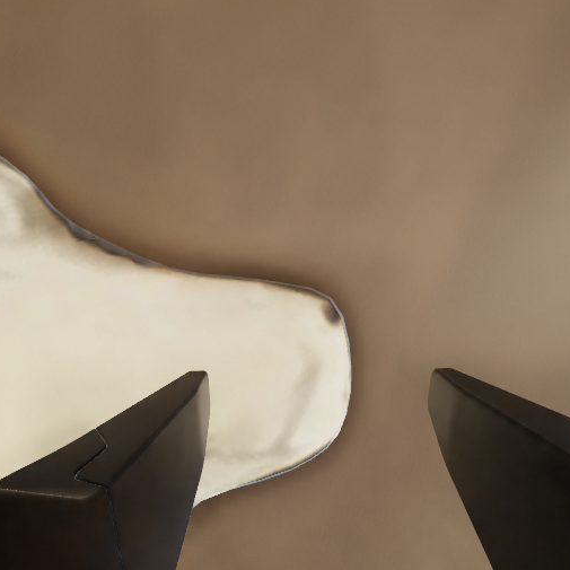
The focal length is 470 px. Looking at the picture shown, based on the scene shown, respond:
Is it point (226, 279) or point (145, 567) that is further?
point (226, 279)

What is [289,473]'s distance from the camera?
0.17 m

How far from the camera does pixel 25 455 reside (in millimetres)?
153

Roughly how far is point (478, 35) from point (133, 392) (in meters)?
0.18

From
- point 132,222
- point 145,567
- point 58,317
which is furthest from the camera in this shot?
point 132,222

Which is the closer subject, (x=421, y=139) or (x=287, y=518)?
(x=287, y=518)

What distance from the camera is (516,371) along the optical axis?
0.17 meters

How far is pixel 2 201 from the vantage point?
0.17 meters

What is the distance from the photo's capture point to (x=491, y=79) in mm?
191

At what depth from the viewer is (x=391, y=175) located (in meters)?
0.18

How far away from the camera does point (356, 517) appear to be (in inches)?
6.52

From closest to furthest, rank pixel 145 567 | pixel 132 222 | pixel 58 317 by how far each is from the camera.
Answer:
1. pixel 145 567
2. pixel 58 317
3. pixel 132 222

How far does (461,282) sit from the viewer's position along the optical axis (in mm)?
179

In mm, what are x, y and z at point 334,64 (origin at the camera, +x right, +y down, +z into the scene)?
(19, -83, 192)

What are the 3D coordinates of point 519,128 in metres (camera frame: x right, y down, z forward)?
(0.089, -0.058, 0.188)

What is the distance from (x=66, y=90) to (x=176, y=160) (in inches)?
2.01

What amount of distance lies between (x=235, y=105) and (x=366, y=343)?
0.340 feet

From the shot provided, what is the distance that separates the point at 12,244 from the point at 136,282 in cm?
4.6

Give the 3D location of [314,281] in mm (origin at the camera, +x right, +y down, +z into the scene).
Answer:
(11, 0, 179)

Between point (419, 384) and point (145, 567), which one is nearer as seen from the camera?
point (145, 567)

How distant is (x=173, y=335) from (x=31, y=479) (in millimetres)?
105

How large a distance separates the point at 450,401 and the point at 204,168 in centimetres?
13.1

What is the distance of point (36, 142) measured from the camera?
186mm
